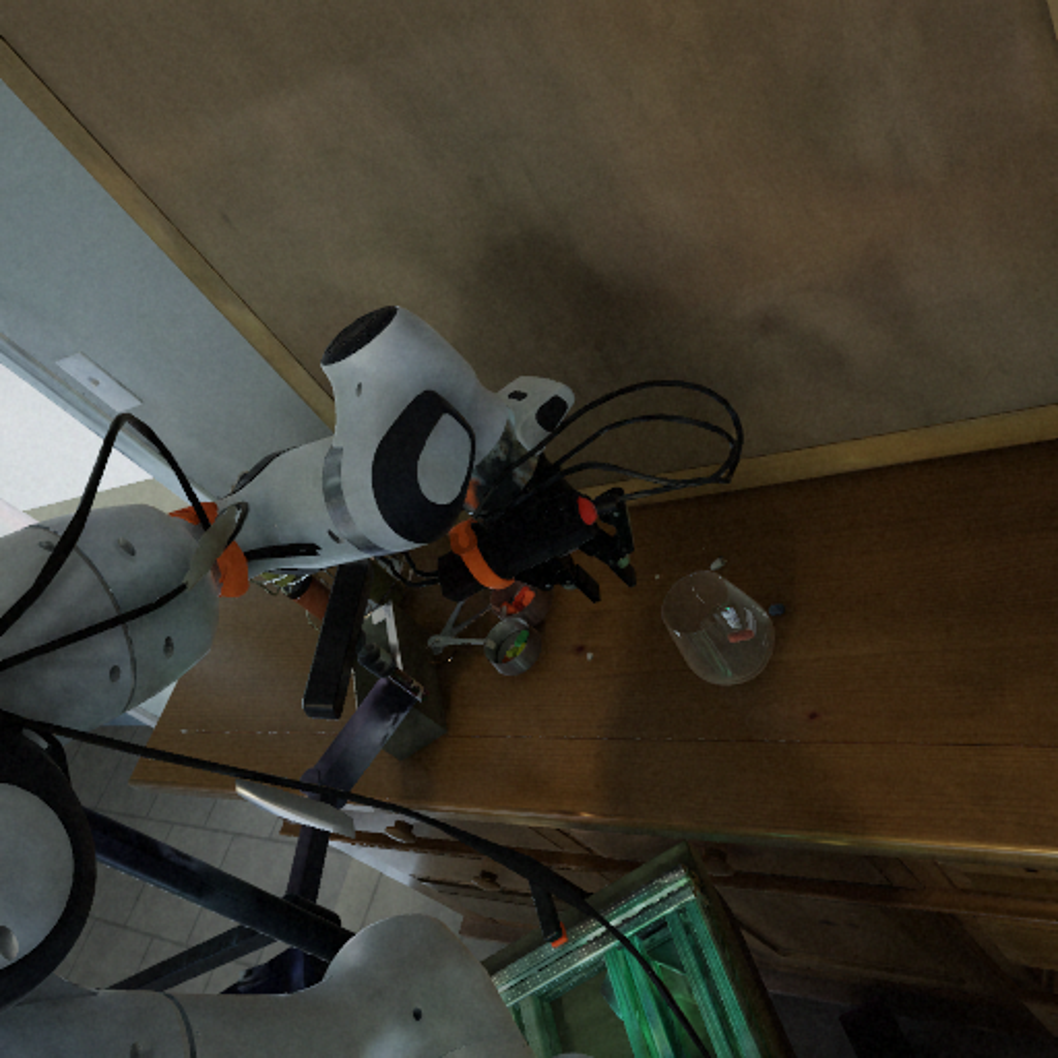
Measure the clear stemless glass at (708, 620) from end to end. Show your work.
Real size ≈ 11.2 cm
Edge pixels: (673, 585), (760, 671)
Size in the image = √((760 − 673)² + (671 − 585)²) = 122 px
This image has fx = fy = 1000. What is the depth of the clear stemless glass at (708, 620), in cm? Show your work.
Depth = focal length × real size / size in the image = 1000 × 11.2 / 122 = 91.8 cm
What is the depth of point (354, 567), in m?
1.027
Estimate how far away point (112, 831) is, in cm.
76.5
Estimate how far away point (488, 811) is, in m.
1.070
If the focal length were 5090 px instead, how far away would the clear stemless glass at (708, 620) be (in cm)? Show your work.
Depth = focal length × real size / size in the image = 5090 × 11.2 / 122 = 467.3 cm
